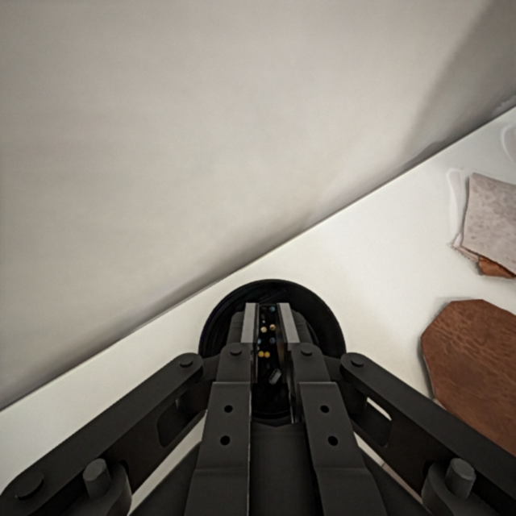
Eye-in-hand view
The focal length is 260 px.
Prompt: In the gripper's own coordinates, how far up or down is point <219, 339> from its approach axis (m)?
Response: down 0.035

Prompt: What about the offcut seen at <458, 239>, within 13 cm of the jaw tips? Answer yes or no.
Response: no

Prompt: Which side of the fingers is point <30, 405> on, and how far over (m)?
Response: left 0.172

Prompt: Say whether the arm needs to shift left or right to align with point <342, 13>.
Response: right

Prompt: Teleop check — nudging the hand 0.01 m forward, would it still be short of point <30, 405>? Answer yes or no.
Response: yes

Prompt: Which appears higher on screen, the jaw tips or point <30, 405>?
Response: the jaw tips

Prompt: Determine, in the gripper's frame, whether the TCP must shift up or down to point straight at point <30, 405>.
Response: down

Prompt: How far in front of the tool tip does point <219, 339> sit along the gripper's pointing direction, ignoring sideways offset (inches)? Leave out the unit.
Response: 1.3

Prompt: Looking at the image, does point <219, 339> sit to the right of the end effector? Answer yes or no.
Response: no

